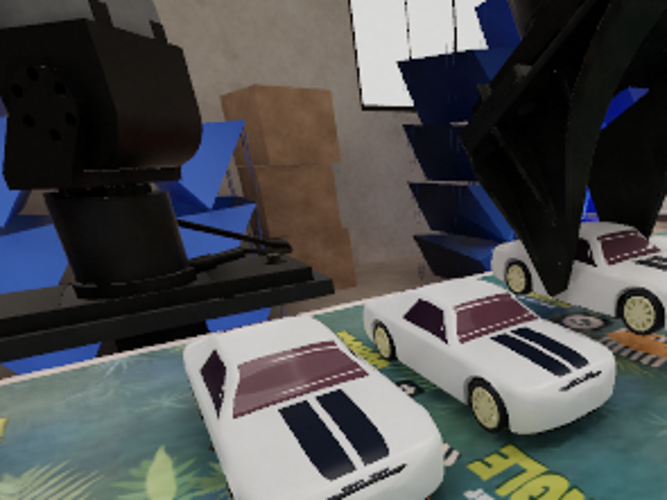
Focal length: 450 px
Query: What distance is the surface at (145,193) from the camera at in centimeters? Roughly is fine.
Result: 35
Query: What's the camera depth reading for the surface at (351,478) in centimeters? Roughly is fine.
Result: 10
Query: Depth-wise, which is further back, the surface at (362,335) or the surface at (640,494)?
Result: surface at (362,335)
